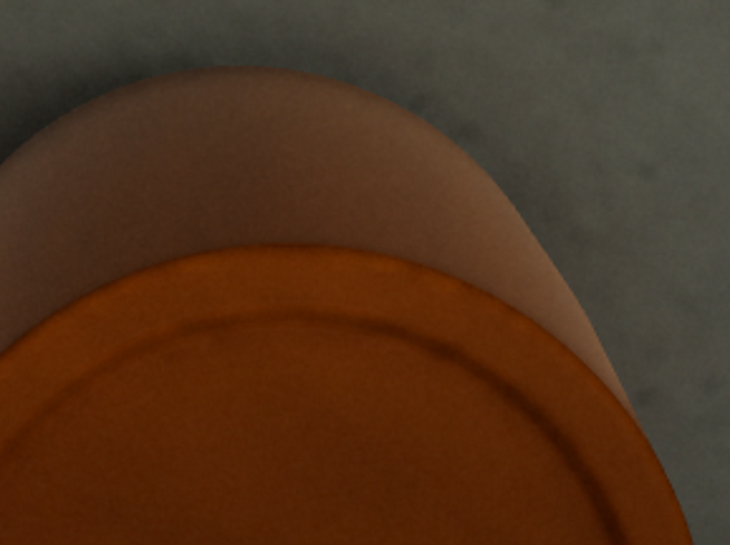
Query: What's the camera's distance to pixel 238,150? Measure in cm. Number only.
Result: 11.7
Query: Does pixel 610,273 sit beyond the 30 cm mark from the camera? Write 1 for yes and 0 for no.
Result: 0
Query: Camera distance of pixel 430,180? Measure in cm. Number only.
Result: 12.2
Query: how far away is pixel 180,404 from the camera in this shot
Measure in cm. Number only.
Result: 9.2
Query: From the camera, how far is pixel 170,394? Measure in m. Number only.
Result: 0.092
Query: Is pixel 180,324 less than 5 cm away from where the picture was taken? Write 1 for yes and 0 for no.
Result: 0
